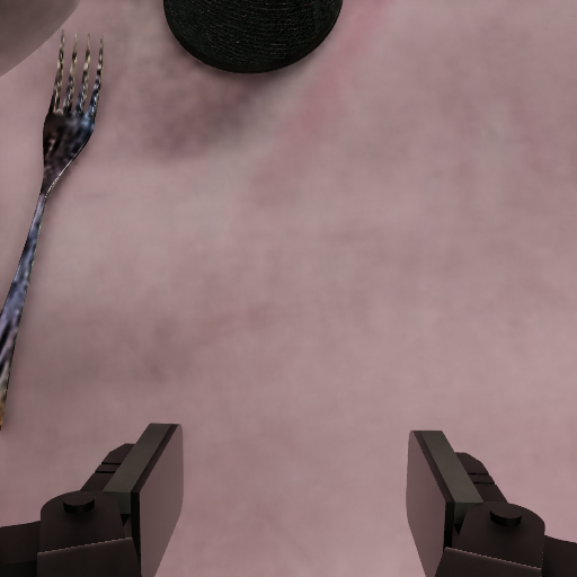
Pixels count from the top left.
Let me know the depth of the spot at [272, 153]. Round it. About 11 in from the camera.
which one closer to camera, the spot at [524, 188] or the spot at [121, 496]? The spot at [121, 496] is in front.
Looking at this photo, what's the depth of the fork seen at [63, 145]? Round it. I'd say 12 in.
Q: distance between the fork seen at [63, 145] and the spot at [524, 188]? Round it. About 8 in.
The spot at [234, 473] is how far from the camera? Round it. That's 10 in.
